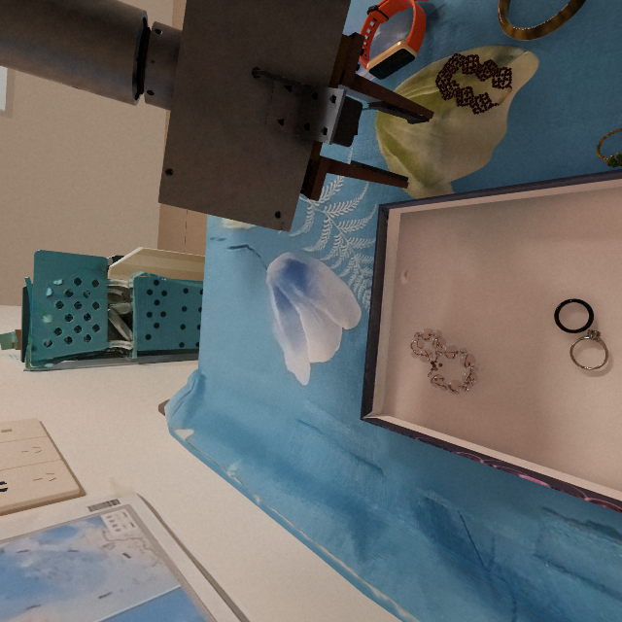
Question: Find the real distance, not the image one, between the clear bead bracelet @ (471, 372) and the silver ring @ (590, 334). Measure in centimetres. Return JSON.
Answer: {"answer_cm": 8.0}

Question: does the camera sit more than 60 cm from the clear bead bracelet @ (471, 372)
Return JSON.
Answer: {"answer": false}

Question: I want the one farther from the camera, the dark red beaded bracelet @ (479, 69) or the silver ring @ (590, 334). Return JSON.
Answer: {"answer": "dark red beaded bracelet"}

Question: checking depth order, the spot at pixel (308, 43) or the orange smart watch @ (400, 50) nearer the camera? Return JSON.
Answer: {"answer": "spot at pixel (308, 43)"}

